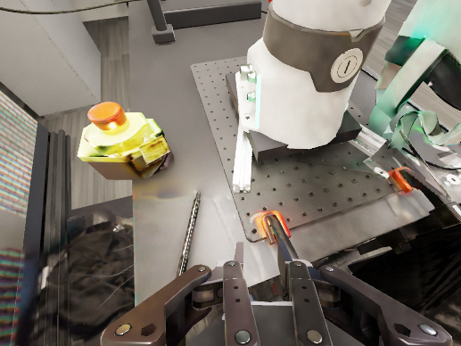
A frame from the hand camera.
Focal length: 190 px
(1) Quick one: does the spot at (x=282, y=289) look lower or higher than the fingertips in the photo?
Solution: lower
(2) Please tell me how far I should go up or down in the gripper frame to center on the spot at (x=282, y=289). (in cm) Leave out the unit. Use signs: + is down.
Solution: 10
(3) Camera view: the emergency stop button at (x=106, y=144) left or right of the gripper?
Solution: left
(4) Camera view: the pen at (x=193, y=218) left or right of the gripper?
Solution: left
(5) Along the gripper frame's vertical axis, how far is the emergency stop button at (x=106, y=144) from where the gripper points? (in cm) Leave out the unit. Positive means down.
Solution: -10
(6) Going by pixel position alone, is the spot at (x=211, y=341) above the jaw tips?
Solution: no
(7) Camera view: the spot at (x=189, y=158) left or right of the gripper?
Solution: left
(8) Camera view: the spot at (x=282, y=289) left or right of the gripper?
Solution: right
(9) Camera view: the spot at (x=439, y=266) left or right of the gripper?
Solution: right
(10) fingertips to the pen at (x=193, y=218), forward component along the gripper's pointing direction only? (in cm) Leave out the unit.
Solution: 10
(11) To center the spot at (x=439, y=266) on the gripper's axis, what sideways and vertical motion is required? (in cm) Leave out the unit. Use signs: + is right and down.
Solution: [21, 4]
